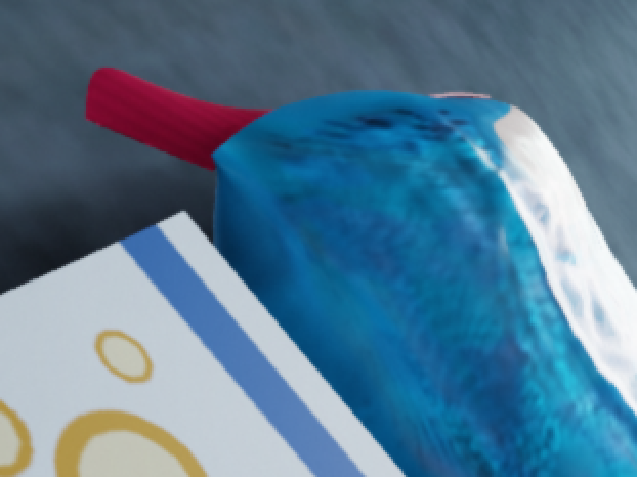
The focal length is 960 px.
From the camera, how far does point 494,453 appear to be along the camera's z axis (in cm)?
17.2

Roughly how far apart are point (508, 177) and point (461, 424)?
2.01 inches

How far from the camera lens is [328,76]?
0.876ft

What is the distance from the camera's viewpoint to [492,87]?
32.6 cm

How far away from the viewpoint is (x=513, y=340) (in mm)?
179

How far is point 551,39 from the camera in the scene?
0.383 m

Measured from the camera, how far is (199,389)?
0.435 feet

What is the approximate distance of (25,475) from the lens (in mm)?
111

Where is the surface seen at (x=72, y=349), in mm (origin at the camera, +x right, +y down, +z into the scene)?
(-30, 14, 125)

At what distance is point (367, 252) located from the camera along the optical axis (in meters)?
0.169

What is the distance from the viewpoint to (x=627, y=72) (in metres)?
0.419

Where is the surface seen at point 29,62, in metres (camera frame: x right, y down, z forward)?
(-0.054, -0.033, 0.204)

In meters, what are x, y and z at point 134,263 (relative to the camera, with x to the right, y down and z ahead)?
(-0.025, 0.004, 0.140)

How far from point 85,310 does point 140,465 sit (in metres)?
0.022
